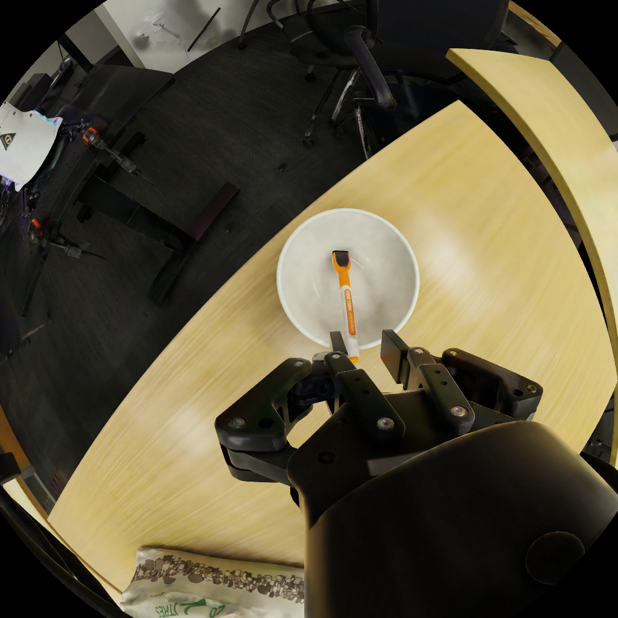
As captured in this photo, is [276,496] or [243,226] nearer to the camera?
[276,496]

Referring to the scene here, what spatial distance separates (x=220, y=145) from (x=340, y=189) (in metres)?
1.112

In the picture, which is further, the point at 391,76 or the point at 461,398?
the point at 391,76

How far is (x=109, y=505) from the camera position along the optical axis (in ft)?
0.905

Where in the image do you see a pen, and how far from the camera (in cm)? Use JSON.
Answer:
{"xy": [350, 332], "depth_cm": 21.0}

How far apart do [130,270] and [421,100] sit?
54.34 inches

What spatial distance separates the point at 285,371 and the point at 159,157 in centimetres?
148.7

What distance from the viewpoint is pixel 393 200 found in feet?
0.921

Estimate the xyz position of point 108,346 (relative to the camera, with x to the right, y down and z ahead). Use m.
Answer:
(-1.037, 0.195, 1.019)

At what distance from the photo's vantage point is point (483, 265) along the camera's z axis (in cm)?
27.8

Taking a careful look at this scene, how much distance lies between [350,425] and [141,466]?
393 millimetres

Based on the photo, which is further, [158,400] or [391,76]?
[391,76]

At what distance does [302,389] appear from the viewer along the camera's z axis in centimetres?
11.6

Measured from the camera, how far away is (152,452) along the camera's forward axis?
0.911ft

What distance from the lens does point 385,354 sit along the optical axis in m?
0.159

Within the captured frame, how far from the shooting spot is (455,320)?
278 mm

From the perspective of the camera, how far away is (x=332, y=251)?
261 mm

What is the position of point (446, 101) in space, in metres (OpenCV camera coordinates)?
(0.437, -0.659, 0.533)
